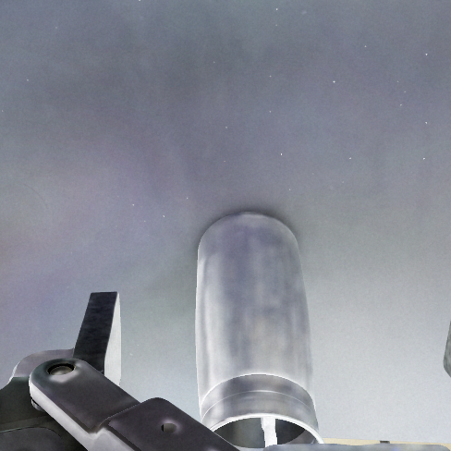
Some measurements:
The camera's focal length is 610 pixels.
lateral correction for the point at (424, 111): Right.
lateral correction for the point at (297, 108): Right.
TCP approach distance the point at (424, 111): 34.6 centimeters.
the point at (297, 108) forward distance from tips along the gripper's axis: 35.3 centimeters.
